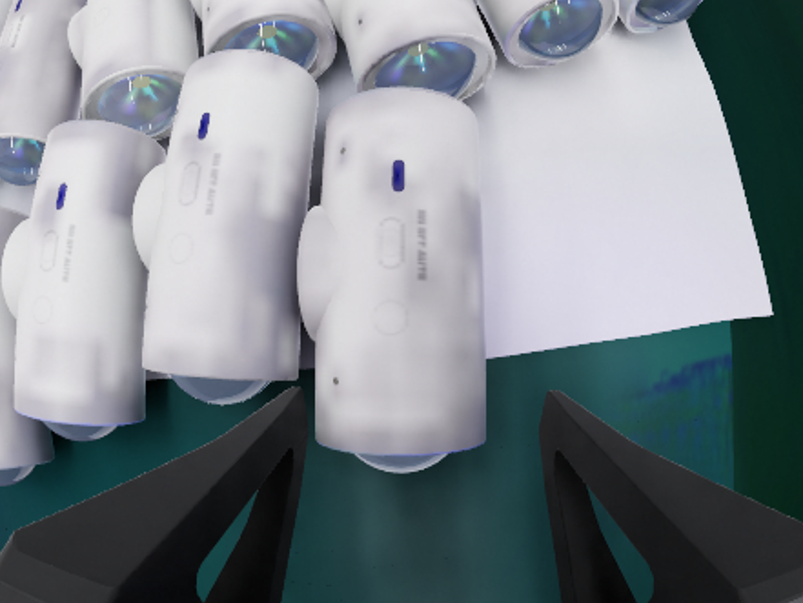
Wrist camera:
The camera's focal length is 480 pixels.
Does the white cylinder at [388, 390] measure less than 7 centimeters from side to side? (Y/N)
Y

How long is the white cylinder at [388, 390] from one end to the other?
10.1 centimeters

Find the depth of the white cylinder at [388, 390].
10.9 centimeters

